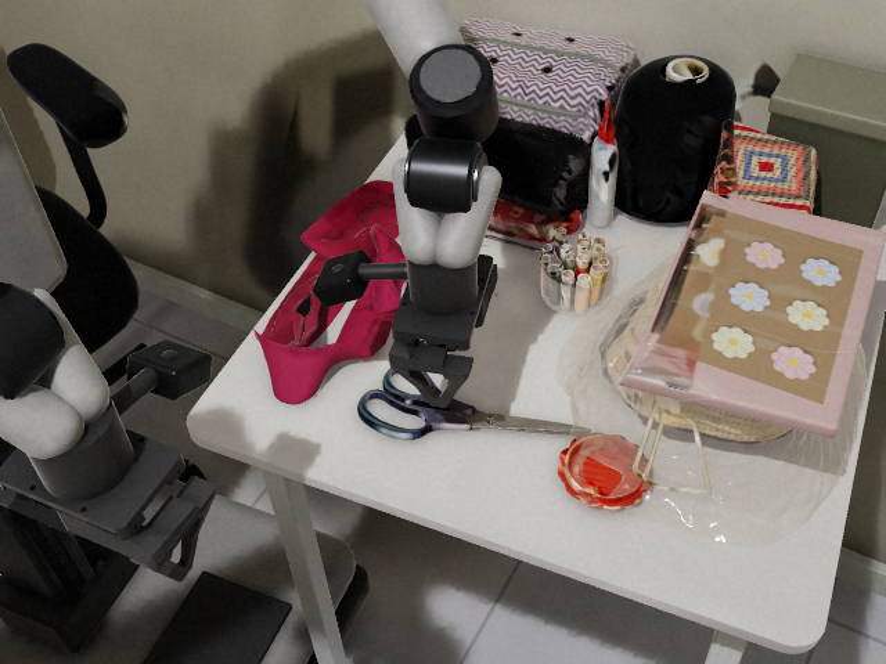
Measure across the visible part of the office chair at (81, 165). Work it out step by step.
Actual size ≈ 42.8 cm
Edges: (59, 51), (114, 335)
Size in the image = √((114 − 59)² + (335 − 51)²) = 289 px
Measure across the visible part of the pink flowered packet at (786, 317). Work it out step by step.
Actual size ≈ 16.6 cm
Edges: (663, 286), (861, 336)
Size in the image = √((861 − 663)² + (336 − 286)²) = 204 px
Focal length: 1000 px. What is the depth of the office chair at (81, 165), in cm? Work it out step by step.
Depth = focal length × actual size / size in the image = 1000 × 42.8 / 289 = 148.1 cm
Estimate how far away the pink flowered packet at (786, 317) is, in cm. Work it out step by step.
Depth = focal length × actual size / size in the image = 1000 × 16.6 / 204 = 81.4 cm
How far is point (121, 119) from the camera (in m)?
1.378
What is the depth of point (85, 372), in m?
0.589
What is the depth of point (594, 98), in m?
1.104
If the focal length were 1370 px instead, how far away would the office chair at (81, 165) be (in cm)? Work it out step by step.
Depth = focal length × actual size / size in the image = 1370 × 42.8 / 289 = 202.9 cm
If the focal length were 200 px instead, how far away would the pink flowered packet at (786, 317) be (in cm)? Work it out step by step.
Depth = focal length × actual size / size in the image = 200 × 16.6 / 204 = 16.3 cm
